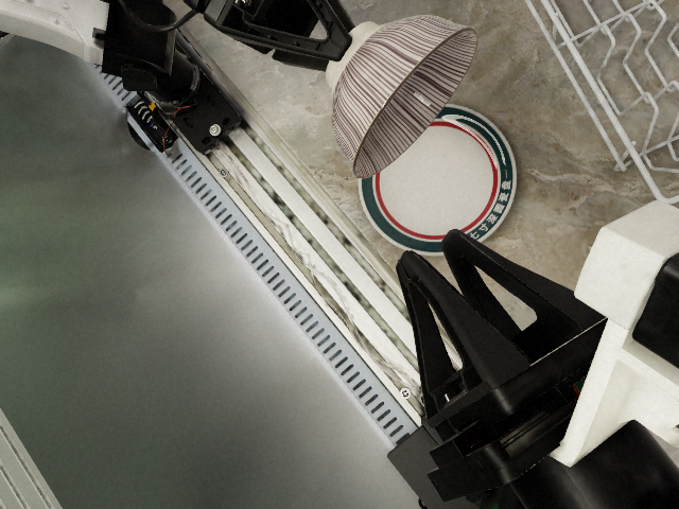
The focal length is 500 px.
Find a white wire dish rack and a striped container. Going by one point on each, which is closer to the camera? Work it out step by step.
White wire dish rack: pixel (590, 81), depth ~ 45.7 cm
Striped container: pixel (397, 86), depth ~ 26.5 cm
Comparison: 26.5 < 45.7
Closer to the camera: striped container
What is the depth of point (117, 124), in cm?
68.3
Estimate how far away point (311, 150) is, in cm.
62.7
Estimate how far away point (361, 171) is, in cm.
33.7
